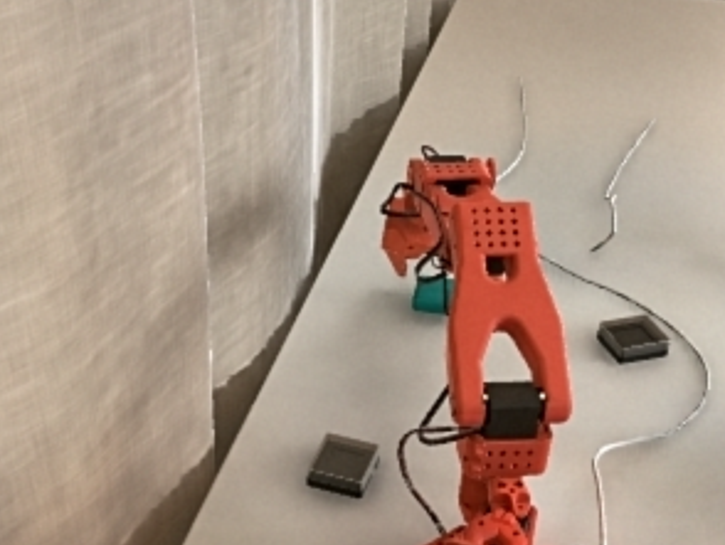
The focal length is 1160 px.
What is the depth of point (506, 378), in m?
0.939
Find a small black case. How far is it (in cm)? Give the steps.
Location: (331, 457)
Opposite edges: (313, 458), (374, 473)
Span in pixels = √((374 - 313)² + (473 - 458)²) = 63 px
True span ≈ 4.5 cm
Depth = focal length · true span / span in pixels = 1160 · 4.5 / 63 = 82.9 cm
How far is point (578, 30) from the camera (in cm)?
156.2
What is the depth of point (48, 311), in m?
0.646
